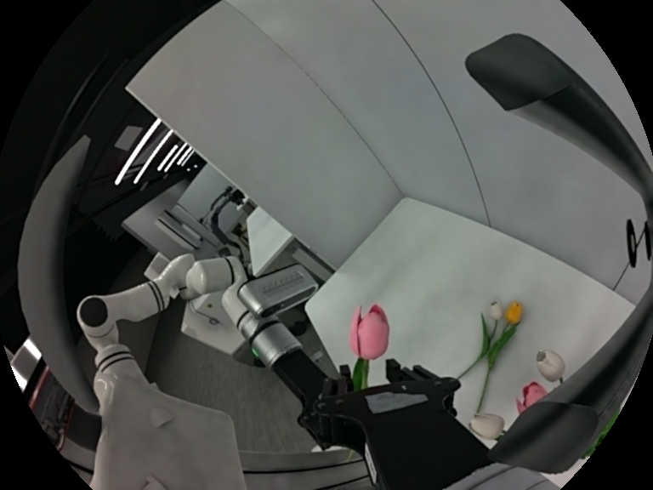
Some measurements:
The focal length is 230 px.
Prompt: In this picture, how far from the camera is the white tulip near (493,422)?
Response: 16.3 centimetres

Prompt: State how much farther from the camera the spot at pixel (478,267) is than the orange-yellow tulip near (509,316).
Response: 15.3 centimetres

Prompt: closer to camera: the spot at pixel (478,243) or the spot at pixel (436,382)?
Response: The spot at pixel (436,382)

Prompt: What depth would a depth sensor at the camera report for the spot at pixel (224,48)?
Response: 47.0 centimetres

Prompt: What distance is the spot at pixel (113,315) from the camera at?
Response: 29.6 centimetres

